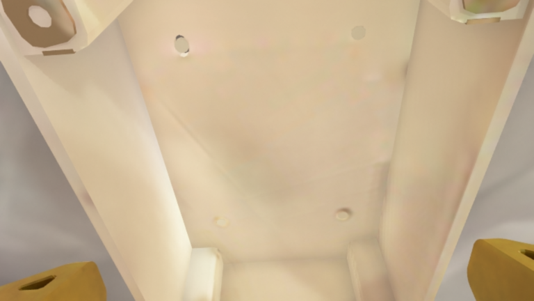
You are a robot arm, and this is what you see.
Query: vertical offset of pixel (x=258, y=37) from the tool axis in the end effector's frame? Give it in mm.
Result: up 53 millimetres
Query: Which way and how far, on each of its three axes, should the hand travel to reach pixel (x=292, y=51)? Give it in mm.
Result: right 2 millimetres, up 50 millimetres, forward 15 millimetres
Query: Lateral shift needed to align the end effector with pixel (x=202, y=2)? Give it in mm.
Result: left 17 millimetres
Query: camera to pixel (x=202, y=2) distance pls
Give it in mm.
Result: 75 millimetres
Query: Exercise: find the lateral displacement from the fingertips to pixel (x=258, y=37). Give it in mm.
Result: left 5 millimetres
